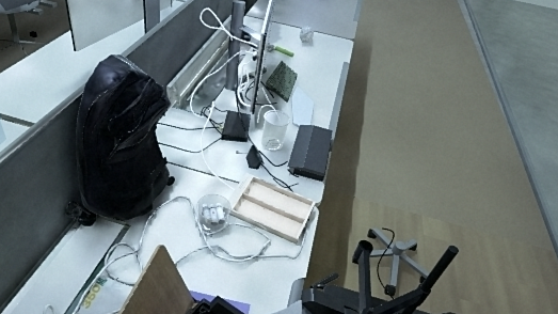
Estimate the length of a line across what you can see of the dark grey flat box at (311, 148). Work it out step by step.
Physical span: about 14.7 cm
Edges: (294, 144), (328, 153)
Apparent span = sqrt((328 - 294)^2 + (153 - 144)^2) = 35 px
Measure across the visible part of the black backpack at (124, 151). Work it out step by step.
Physical span: about 48.9 cm
Edges: (116, 218), (136, 66)
Apparent span = sqrt((136 - 116)^2 + (218 - 66)^2) = 153 px
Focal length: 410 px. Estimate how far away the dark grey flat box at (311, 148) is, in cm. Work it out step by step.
Depth = focal length * physical span / apparent span = 410 * 14.7 / 35 = 172.2 cm
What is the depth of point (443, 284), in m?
2.20
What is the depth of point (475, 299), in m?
2.15
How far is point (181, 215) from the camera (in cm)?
140.7
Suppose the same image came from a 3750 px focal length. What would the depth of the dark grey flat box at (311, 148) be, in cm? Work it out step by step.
Depth = focal length * physical span / apparent span = 3750 * 14.7 / 35 = 1575.0 cm
